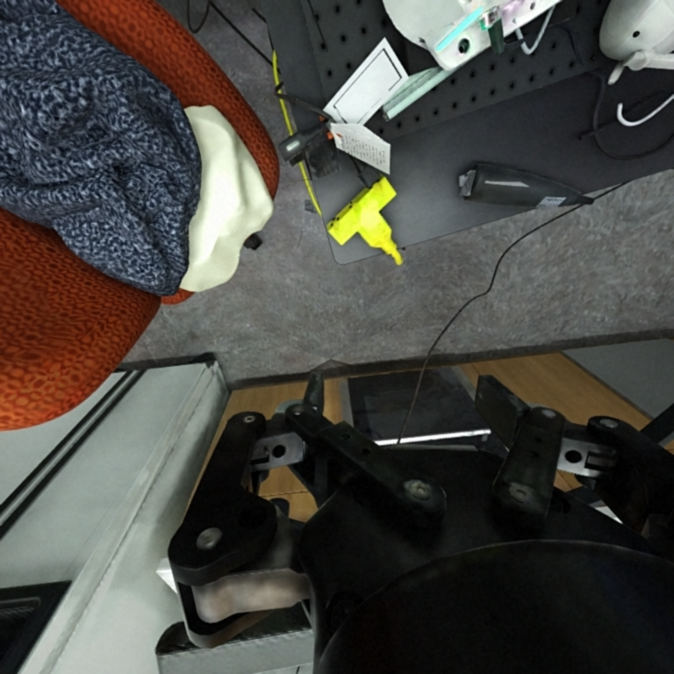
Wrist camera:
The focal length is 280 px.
Euclidean the point at (211,472)–the yellow power outlet splitter at (370,198)	16 inches
the point at (391,347) / the point at (621,417) distance	36 inches
the yellow power outlet splitter at (370,198) range from camera	16 inches
depth to the point at (498,496)	3 inches
the point at (391,347) camera distance	59 inches
distance camera to the point at (621,417)	41 inches
the point at (628,243) depth estimate	51 inches
